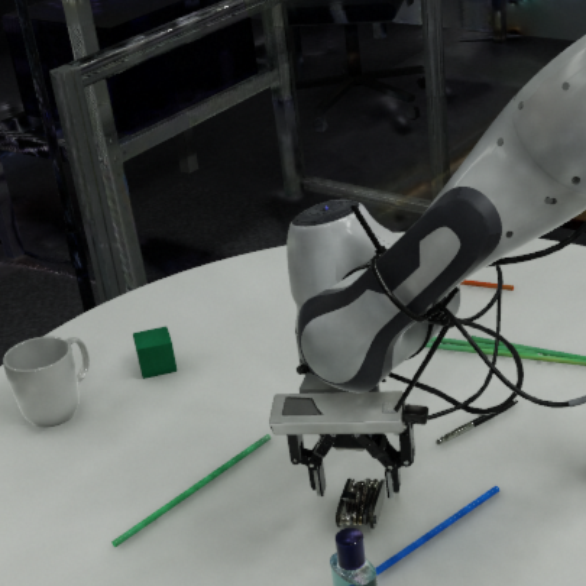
**Question:** How far is the white mug at (36, 365) from the green straw at (129, 533)?
**Answer:** 0.35 m.

**Question:** What's the range from the camera to the white mug at (36, 365)?
**Answer:** 1.61 m.

**Question:** From the surface at (463, 307), how far is the surface at (42, 510)?
**Answer:** 0.68 m.

**Question:** Please estimate how far the surface at (495, 282) lies from the surface at (576, 392).
**Answer:** 0.33 m.

**Question:** How far back from the lens is the surface at (463, 307)?
**Answer:** 1.73 m.

**Question:** I'm wondering how far the surface at (300, 336) is from the surface at (508, 442).
**Answer:** 0.46 m.

**Question:** Which sits further from the lens, the surface at (42, 510) or the surface at (300, 336)?
**Answer:** The surface at (42, 510).

**Question:** Depth ordering question: the surface at (528, 405) in front of the surface at (495, 282) relative to the camera? True or false?
**Answer:** True.

